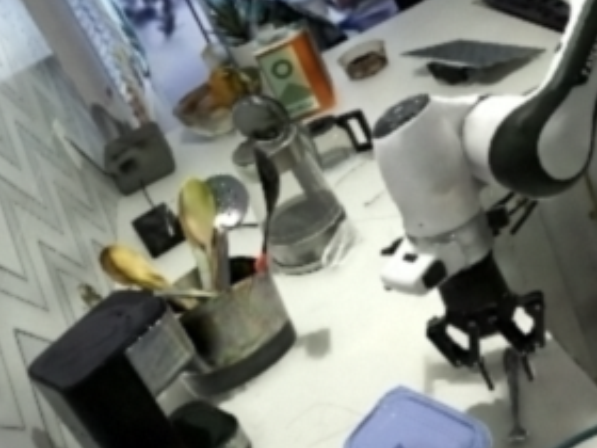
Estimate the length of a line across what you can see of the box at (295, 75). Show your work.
True size ≈ 24.1 cm
Endpoints: (276, 30), (313, 114)
Size in the image = sqrt((313 - 276)^2 + (114 - 30)^2) = 92 px
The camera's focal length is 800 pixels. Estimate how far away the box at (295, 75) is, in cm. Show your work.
Depth = focal length * true size / size in the image = 800 * 24.1 / 92 = 209.6 cm
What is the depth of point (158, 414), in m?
0.964
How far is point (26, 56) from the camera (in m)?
1.959
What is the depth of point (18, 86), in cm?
174.5
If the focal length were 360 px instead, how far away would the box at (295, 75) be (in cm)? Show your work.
Depth = focal length * true size / size in the image = 360 * 24.1 / 92 = 94.3 cm
